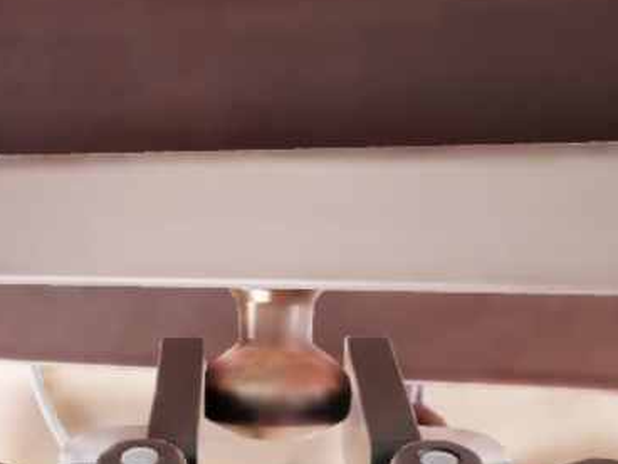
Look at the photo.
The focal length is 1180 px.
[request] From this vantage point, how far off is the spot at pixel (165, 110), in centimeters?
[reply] Around 23.6 cm.
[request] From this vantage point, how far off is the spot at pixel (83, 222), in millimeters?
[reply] Around 140 mm.
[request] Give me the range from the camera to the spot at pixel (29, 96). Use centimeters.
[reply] Around 24.5 cm.
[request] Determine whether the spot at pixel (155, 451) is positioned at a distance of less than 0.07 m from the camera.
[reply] No.
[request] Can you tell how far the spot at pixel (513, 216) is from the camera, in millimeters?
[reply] Around 126 mm.
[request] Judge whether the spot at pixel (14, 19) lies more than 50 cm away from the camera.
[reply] No.
